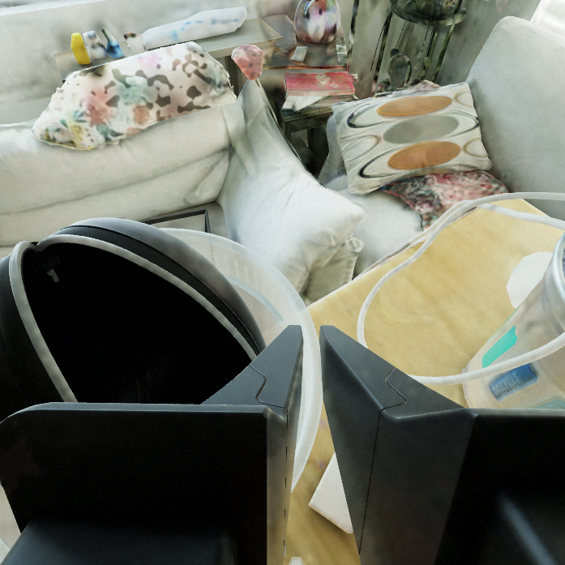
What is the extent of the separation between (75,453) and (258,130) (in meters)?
1.252

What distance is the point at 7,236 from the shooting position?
1.109 meters

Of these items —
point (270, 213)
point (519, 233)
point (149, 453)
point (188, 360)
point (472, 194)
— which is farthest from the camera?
point (472, 194)

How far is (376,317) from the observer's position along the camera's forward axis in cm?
27.6

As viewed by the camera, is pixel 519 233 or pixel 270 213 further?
pixel 270 213

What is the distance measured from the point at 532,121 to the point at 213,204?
101.5 cm

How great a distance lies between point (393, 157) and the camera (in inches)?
42.33

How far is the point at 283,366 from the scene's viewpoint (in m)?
0.074

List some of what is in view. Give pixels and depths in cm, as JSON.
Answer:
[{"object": "white cable", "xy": [550, 221], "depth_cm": 16.5}, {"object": "flowered cushion", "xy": [156, 86], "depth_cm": 103.7}, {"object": "potted plant", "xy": [436, 5], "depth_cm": 116.9}, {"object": "patterned cushion", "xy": [397, 139], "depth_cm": 107.5}]

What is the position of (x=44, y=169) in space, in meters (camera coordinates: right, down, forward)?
(-0.699, -0.333, 1.036)

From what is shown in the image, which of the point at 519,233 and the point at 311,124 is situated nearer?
the point at 519,233

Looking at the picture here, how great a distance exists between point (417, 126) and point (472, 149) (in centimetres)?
19.1

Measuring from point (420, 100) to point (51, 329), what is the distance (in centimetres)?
125.9

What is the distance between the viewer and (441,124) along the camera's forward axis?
3.578 ft

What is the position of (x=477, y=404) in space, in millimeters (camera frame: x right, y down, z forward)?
(126, 79, 222)

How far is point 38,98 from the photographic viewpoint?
1.277 metres

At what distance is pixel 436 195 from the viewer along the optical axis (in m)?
1.066

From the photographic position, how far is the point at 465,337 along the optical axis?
0.266 metres
